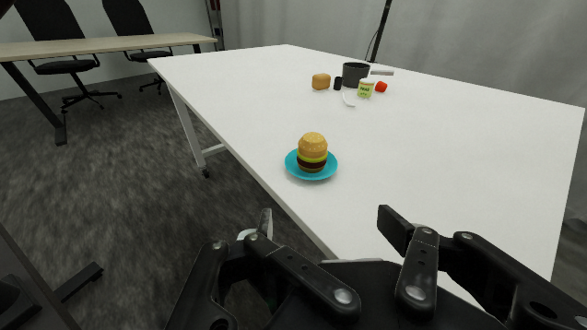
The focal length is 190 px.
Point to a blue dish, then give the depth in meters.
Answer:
[333,163], 0.349 meters

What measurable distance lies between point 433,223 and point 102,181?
2.013 metres

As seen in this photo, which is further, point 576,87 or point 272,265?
point 576,87

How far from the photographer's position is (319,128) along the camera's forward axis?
0.469 m

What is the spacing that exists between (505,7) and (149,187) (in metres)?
2.434

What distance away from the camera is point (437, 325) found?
0.206 feet

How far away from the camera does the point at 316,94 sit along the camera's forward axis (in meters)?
0.650

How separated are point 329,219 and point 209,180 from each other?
139.4cm

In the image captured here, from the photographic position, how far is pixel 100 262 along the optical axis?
3.280 ft

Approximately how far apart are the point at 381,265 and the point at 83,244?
63.01 inches

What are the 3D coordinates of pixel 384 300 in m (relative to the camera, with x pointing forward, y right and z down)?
(0.072, 0.034, 0.050)

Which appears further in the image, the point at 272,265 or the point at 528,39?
the point at 528,39

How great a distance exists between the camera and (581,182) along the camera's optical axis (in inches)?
42.75

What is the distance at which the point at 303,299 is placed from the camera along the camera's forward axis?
7.3 cm

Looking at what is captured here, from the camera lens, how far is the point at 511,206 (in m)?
0.292

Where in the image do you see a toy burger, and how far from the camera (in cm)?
(309, 146), 30.6 cm

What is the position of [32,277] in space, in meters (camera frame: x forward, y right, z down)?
(0.198, -0.266, 0.115)

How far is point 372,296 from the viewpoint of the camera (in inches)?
2.90
